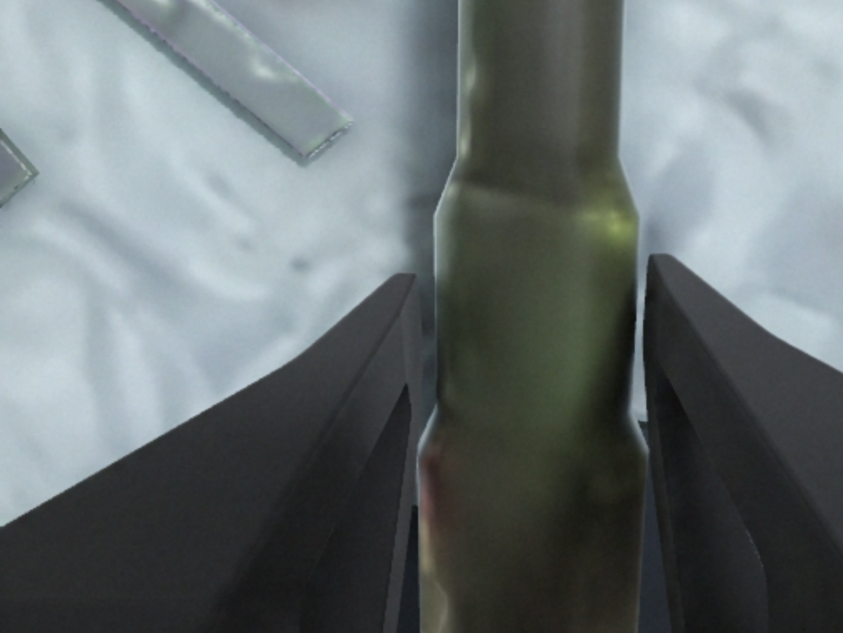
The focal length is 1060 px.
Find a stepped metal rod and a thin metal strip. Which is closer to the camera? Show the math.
Stepped metal rod: at (512, 405), depth ≈ 12.3 cm
Thin metal strip: at (170, 4), depth ≈ 15.2 cm
Depths: 12.3 < 15.2
Closer: stepped metal rod
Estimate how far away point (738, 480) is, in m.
0.083
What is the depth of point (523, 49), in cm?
12.1
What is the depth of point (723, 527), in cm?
11.3
